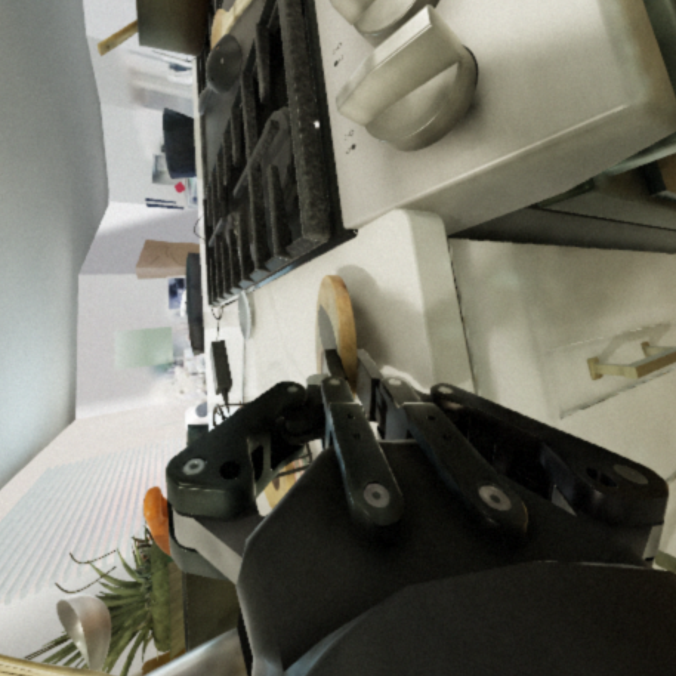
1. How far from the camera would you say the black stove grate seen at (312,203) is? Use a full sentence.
Looking through the camera, the black stove grate seen at (312,203) is about 18.7 centimetres away.
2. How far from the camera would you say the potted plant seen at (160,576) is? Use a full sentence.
The estimated depth of the potted plant seen at (160,576) from the camera is 59.3 centimetres.
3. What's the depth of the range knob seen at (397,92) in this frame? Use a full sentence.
The depth at the range knob seen at (397,92) is 12.5 centimetres.
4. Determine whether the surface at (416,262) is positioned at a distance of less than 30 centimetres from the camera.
yes
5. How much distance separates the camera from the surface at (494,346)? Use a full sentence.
Measured from the camera, the surface at (494,346) is 23.1 centimetres away.
